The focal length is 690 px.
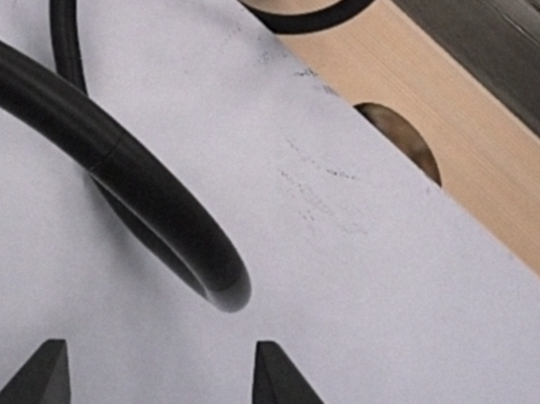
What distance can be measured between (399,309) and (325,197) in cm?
4.0

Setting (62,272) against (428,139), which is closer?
(62,272)

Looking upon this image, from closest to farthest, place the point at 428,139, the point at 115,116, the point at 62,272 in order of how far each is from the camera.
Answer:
the point at 62,272 → the point at 115,116 → the point at 428,139

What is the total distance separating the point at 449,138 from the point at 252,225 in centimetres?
14.2

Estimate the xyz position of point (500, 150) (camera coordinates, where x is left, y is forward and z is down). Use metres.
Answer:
(-0.105, 0.331, -0.025)

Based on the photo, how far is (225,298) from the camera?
0.356 feet

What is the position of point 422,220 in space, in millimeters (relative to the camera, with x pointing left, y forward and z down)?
(-51, 246, 6)

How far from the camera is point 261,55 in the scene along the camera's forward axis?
0.767ft

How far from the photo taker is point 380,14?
12.70 inches

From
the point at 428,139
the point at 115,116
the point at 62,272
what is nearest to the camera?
the point at 62,272

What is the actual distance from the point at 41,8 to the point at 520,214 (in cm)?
22.5

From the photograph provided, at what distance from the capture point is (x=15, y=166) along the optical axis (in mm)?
166

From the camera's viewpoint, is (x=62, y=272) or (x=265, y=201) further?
(x=265, y=201)

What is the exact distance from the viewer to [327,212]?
0.728 ft

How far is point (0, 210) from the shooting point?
15.9 centimetres

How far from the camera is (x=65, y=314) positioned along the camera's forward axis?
0.16 metres

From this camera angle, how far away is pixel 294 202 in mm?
215

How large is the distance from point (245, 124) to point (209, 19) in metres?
0.04

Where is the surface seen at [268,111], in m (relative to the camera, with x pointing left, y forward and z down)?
(0.001, 0.225, -0.030)

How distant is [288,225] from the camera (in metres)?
0.21

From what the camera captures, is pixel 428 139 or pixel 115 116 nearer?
pixel 115 116

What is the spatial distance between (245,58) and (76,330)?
0.363 feet

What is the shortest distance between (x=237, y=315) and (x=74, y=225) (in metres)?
0.05
